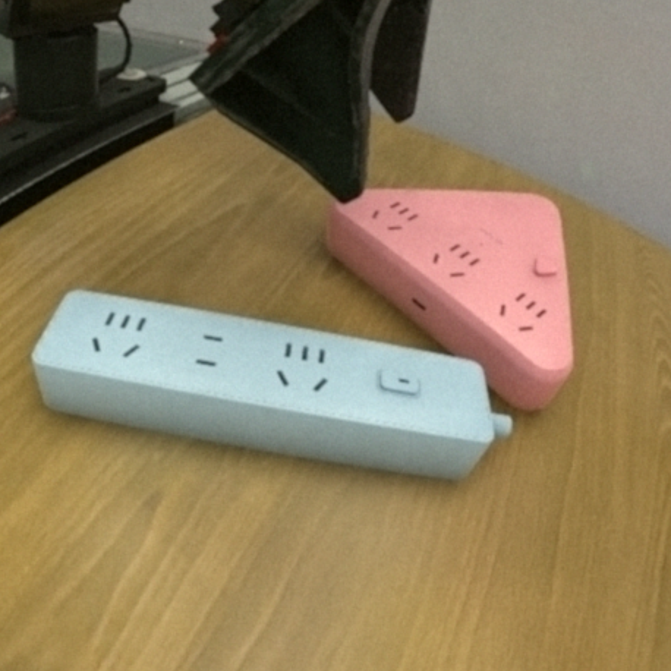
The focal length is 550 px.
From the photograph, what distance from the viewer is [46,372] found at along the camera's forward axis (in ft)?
0.580

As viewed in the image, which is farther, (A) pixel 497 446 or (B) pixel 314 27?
(A) pixel 497 446

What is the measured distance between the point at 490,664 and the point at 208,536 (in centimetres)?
10.7

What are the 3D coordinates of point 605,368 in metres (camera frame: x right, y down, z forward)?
(0.155, 0.017, 0.288)

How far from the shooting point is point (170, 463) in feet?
0.626

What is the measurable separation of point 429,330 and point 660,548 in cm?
15.3

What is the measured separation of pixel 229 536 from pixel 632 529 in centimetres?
17.5

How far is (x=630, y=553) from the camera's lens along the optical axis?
0.201 m

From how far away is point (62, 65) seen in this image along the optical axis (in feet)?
0.995

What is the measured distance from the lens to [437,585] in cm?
17.7

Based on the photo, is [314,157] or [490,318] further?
[490,318]

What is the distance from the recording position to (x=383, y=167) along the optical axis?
40.4 centimetres

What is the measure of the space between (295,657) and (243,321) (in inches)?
4.86

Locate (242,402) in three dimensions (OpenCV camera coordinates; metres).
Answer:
(-0.031, 0.022, 0.182)

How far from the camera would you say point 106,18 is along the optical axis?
1.025 feet

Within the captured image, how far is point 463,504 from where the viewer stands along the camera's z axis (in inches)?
8.05

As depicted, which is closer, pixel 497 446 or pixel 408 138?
pixel 497 446
